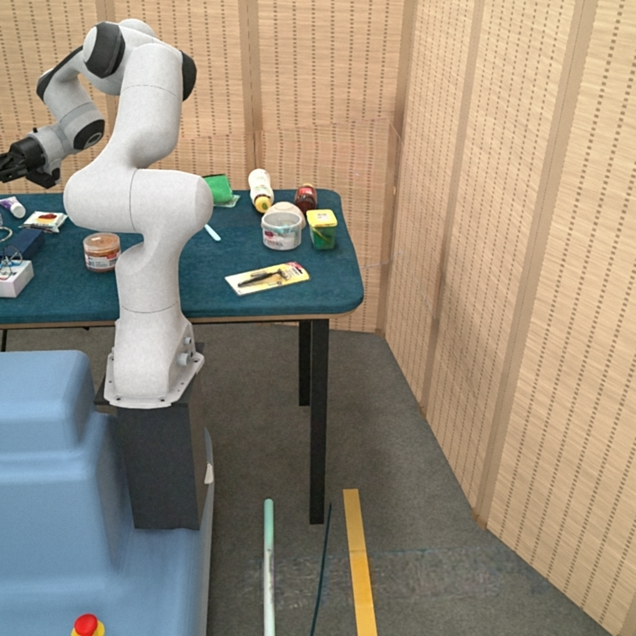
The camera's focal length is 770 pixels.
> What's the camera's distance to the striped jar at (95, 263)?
181 centimetres
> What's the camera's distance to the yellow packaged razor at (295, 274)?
182 centimetres
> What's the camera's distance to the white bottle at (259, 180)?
220 centimetres
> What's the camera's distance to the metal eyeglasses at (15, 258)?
176 centimetres
